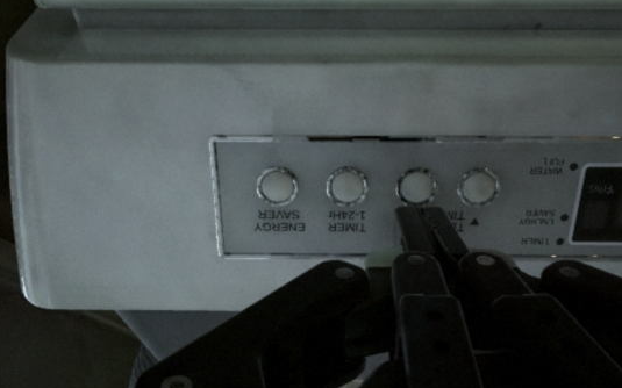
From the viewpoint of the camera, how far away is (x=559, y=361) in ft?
0.269

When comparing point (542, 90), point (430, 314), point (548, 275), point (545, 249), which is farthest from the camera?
point (545, 249)

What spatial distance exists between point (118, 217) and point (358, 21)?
11.6 centimetres

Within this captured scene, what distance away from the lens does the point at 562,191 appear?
7.20 inches

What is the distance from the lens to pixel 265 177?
185 millimetres

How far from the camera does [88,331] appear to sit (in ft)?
4.050

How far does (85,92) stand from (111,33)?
0.026 metres

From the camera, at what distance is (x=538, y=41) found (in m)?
0.178

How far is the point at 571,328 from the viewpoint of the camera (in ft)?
0.296

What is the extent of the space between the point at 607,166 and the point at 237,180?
0.133m

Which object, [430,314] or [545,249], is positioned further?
[545,249]

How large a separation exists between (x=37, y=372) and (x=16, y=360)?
0.049 meters

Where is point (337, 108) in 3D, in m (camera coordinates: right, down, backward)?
(0.009, -0.030, -0.176)

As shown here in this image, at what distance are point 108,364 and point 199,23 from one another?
3.938ft

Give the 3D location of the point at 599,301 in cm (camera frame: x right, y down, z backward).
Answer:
(6.3, 2.4, -10.9)

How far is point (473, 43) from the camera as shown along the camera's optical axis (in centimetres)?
17.7

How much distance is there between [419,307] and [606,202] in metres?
0.125

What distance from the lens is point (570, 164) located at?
179 millimetres

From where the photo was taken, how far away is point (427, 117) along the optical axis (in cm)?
17.6

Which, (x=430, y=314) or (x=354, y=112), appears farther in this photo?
(x=354, y=112)

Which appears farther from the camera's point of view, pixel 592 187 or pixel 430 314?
pixel 592 187

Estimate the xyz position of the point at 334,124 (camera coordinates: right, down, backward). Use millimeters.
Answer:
(8, -24, -178)

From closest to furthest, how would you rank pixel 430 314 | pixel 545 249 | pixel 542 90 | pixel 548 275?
1. pixel 430 314
2. pixel 548 275
3. pixel 542 90
4. pixel 545 249
